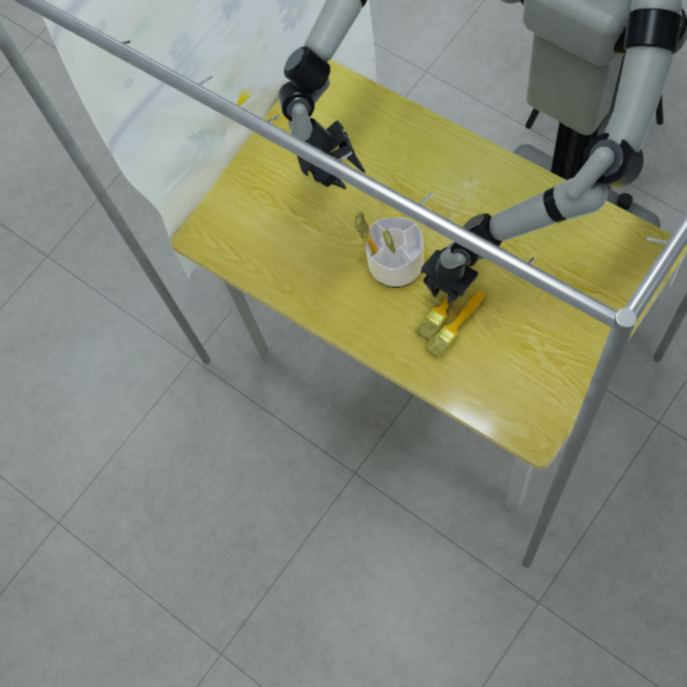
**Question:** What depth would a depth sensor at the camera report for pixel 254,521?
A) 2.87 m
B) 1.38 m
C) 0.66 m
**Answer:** A)

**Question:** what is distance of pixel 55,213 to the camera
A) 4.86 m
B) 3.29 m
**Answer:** B)

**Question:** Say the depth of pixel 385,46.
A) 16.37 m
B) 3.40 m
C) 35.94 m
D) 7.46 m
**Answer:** B)

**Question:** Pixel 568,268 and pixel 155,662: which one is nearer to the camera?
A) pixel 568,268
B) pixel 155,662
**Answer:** A)

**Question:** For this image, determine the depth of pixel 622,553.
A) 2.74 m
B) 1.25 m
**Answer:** A)

